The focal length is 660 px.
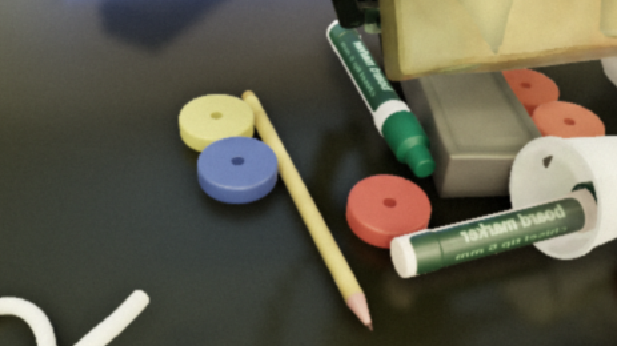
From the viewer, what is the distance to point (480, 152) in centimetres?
29.3

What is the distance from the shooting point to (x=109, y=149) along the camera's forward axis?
12.55 inches

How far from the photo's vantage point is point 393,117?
32.1 cm

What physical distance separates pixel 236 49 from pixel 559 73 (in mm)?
194

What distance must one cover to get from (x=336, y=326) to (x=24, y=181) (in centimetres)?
15.8

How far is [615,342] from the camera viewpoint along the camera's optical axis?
254 millimetres

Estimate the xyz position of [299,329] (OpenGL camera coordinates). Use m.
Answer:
(-0.004, -0.060, -0.250)

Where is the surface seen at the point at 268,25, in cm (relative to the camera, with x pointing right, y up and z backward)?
(-2.5, 9.3, -41.4)

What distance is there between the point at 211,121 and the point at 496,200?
0.142m

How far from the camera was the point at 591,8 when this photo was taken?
0.644 feet

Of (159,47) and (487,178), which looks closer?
(487,178)

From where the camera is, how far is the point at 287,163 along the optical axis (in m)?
0.307

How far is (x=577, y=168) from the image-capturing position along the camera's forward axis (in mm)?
305

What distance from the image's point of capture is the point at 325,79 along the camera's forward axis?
374mm

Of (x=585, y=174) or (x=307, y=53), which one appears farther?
(x=307, y=53)

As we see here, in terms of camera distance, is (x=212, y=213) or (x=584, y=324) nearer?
(x=584, y=324)

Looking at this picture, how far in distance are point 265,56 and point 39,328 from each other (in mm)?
208
